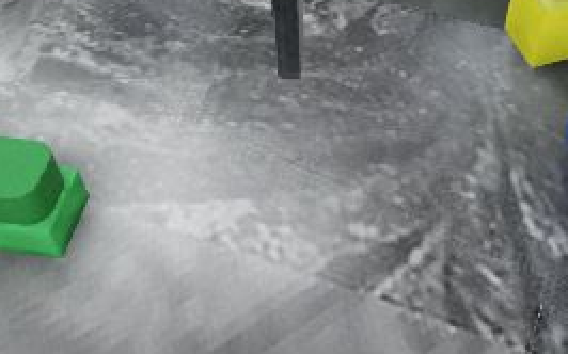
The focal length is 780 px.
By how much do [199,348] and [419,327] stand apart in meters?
0.082

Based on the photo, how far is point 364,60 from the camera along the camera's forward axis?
1.243 ft

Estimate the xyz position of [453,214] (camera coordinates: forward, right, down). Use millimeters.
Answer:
(322, 72, 16)

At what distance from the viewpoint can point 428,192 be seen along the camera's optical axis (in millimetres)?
329

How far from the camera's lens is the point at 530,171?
13.08 inches

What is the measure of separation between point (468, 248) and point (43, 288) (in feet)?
0.545

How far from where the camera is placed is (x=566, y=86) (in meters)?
0.361

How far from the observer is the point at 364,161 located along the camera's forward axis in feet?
1.121

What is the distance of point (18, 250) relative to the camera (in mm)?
322

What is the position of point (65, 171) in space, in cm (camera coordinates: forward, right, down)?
(32.4, -8.4, -0.2)

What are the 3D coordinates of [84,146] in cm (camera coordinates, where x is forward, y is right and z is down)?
(35.6, -8.5, -1.3)

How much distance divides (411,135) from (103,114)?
0.138 metres

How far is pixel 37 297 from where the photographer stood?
1.025 ft

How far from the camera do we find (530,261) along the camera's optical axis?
30.5cm

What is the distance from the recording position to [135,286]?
0.312 meters
